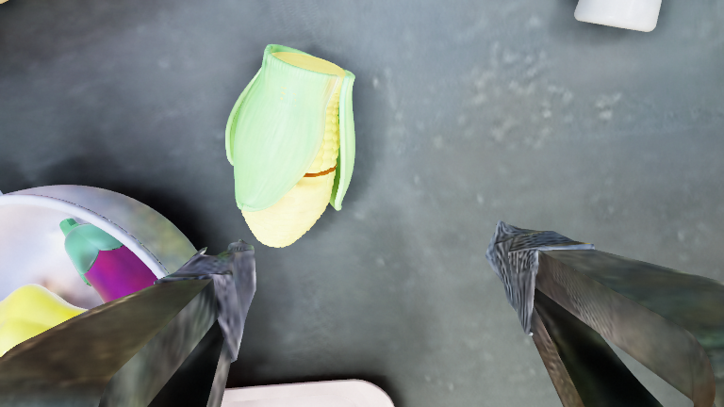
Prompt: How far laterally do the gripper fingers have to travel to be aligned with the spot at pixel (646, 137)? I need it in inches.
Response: Right by 4.4 inches.

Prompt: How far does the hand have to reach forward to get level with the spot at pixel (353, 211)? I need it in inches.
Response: 3.2 inches.

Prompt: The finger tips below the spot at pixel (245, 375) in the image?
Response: No.

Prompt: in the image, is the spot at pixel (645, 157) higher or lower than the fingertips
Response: Higher.

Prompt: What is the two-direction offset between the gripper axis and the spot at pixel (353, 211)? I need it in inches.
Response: Left by 0.1 inches, down by 1.6 inches.

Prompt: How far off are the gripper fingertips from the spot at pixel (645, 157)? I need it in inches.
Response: 5.1 inches.

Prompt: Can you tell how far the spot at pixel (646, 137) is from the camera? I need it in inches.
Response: 8.3 inches.

